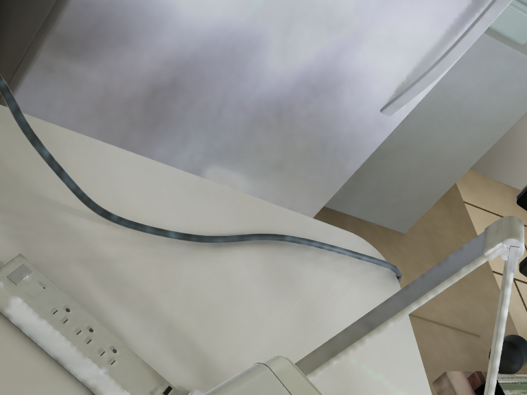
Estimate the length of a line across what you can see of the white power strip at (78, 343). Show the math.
Actual size ≈ 5.2 cm
Opposite edges: (60, 364), (98, 320)
Size in pixels = √((98 − 60)² + (364 − 320)²) = 58 px
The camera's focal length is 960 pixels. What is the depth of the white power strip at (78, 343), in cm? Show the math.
Depth = focal length × actual size / size in pixels = 960 × 5.2 / 58 = 86.1 cm
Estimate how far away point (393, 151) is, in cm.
266.4
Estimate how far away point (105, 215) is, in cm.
98.1
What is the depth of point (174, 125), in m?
1.91
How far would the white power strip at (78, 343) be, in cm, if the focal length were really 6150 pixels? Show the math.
Depth = focal length × actual size / size in pixels = 6150 × 5.2 / 58 = 551.4 cm
